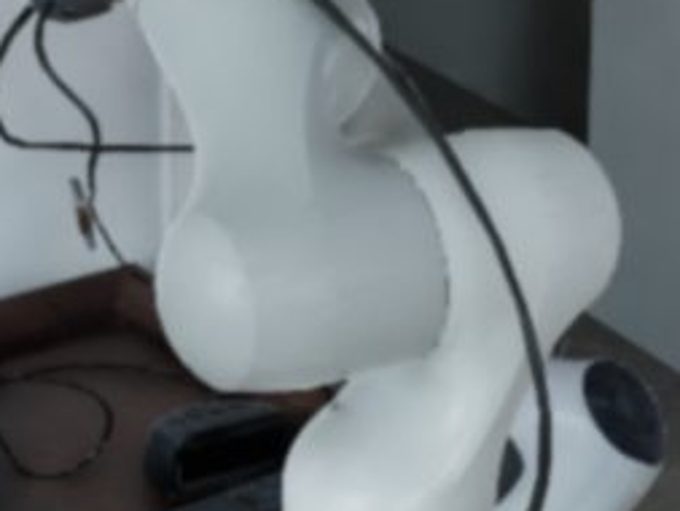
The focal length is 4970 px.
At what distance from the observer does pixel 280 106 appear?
2.520 metres

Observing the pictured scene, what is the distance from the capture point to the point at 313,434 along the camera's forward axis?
8.488 ft

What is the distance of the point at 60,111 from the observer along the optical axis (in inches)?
137.19

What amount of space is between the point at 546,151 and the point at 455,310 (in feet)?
0.337

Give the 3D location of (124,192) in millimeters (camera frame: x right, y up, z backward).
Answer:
(-153, 45, -3542)

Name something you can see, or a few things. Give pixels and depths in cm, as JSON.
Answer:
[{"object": "black clock", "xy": [189, 442], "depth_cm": 323.4}]

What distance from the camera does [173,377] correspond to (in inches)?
134.23

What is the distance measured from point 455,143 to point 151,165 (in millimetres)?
1022

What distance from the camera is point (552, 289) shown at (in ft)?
8.331

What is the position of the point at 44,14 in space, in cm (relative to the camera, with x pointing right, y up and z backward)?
(-16.2, 13.2, -271.7)

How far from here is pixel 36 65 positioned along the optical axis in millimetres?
3459

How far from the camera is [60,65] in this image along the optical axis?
3471 millimetres

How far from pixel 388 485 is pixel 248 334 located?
0.443ft

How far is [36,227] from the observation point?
3507 millimetres

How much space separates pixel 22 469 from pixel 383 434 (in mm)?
752
